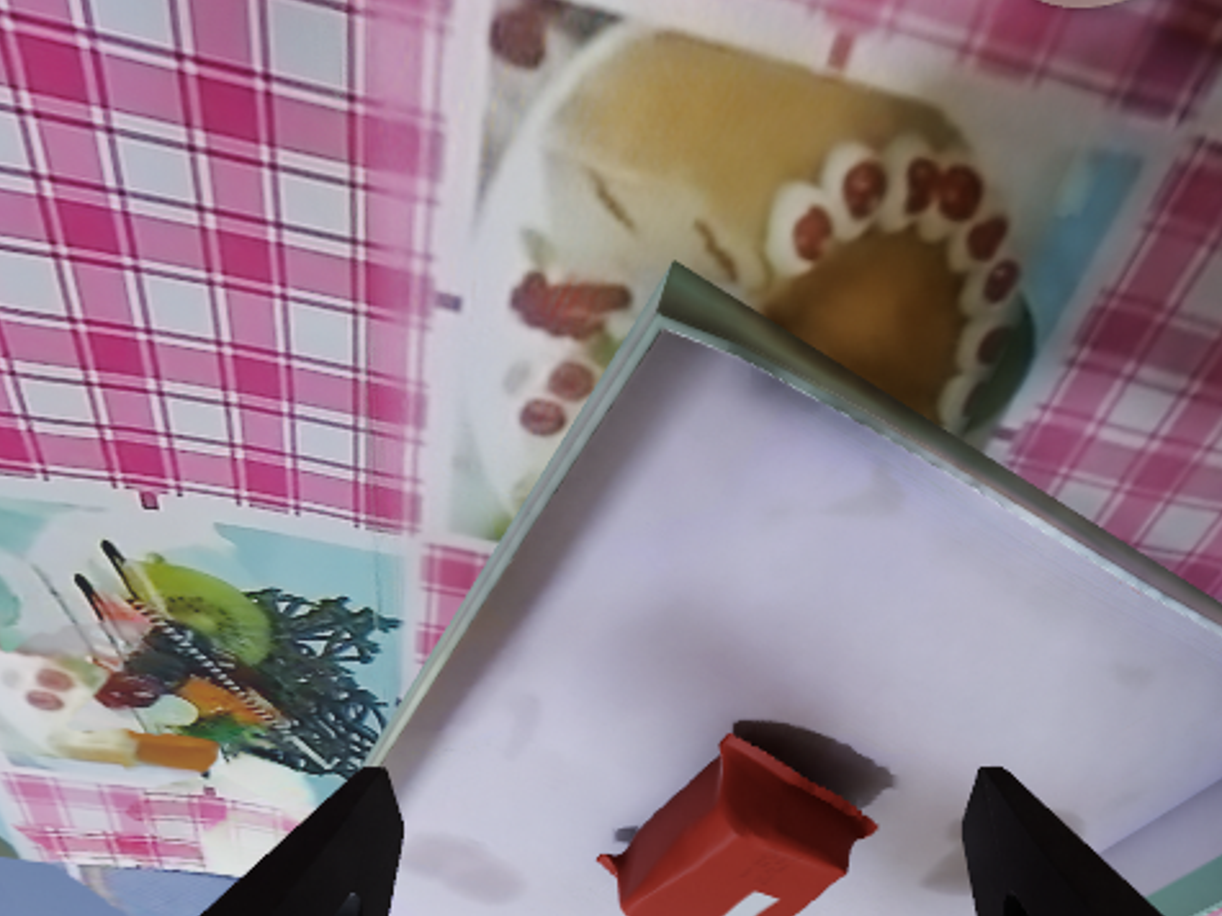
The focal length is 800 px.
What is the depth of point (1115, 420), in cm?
17.5
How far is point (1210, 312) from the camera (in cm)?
16.0
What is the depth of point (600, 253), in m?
0.155
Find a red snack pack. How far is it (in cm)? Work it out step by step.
Location: (731, 847)
Opposite edges: (676, 793), (794, 915)
Size in the image = √((794 − 676)² + (915 − 793)²) = 170 px
Actual size ≈ 5.0 cm
Distance from the camera = focal length × actual size / size in the image = 800 × 5.0 / 170 = 23.5 cm
